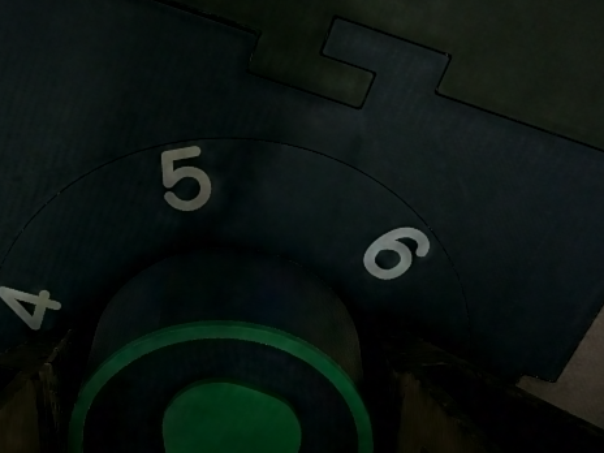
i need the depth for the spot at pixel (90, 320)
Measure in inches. 5.7 in.
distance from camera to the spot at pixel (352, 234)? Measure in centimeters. 13.9 cm.
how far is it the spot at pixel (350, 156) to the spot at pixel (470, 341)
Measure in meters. 0.037 m.
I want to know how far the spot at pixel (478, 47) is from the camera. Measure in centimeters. 12.7 cm.
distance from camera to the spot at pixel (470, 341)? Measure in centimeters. 14.9 cm.
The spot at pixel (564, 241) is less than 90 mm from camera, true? No.
